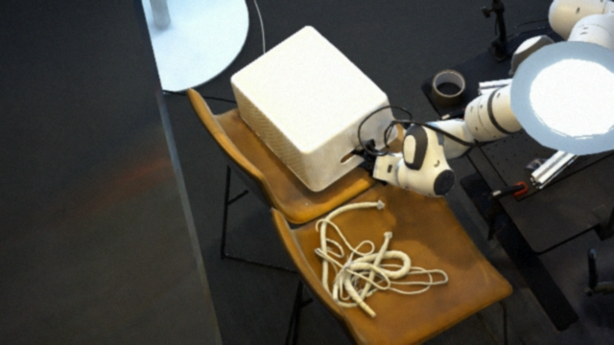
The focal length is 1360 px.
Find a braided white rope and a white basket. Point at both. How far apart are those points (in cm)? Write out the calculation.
Braided white rope: at (366, 204), depth ≈ 357.9 cm
White basket: at (318, 80), depth ≈ 357.5 cm
Offset across the image ≈ 34.7 cm
Depth offset = 357.9 - 357.5 = 0.4 cm
Straight-line distance = sqrt(offset across the image^2 + depth offset^2) = sqrt(34.7^2 + 0.4^2) = 34.7 cm
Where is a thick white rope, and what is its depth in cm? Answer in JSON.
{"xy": [397, 274], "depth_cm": 349.5}
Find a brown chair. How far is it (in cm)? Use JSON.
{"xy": [436, 241], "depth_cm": 355.8}
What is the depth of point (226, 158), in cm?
352.1
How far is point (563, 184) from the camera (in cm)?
355.0
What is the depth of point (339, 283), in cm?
346.3
